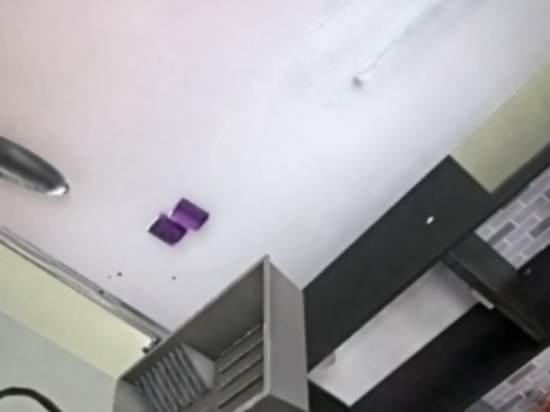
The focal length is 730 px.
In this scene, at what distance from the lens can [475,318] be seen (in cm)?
85.0

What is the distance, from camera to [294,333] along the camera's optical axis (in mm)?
629

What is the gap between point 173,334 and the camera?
72.5cm

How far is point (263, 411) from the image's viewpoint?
0.572m

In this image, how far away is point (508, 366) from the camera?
75.6 cm

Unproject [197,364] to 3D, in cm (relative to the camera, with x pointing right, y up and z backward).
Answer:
(-7.3, -15.5, -72.4)

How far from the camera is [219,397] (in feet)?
2.296

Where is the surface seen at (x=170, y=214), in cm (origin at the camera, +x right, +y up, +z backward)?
(-16.1, -1.5, -116.5)

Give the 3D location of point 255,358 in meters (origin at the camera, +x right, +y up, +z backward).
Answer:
(-0.015, -0.143, -0.685)

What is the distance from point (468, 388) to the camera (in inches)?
31.00

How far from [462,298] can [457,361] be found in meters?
0.078

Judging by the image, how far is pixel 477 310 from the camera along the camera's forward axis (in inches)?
33.73

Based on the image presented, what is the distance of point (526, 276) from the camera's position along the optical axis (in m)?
0.819

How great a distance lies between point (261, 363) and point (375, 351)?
278mm
